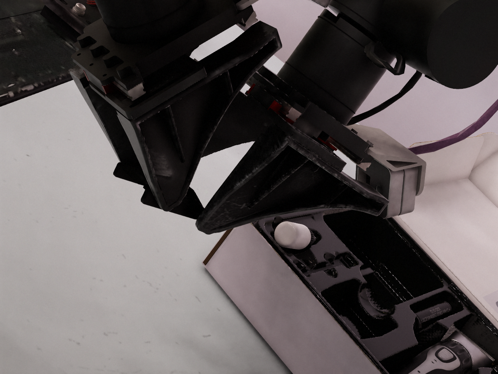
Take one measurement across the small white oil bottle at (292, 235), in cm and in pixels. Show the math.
Physical size ≈ 2.0 cm
Edge pixels: (290, 248), (295, 222)
Size in the image = √((295 - 290)² + (248 - 222)²) = 26 px
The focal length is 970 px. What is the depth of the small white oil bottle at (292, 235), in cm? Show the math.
Distance from the camera = focal length · physical size / size in the image = 970 · 2.0 / 26 = 74.6 cm
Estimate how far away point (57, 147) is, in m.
0.772
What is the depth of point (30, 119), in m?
0.781
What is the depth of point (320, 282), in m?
0.733
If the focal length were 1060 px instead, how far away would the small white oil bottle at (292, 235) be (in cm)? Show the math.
Distance from the camera = focal length · physical size / size in the image = 1060 · 2.0 / 26 = 81.5 cm
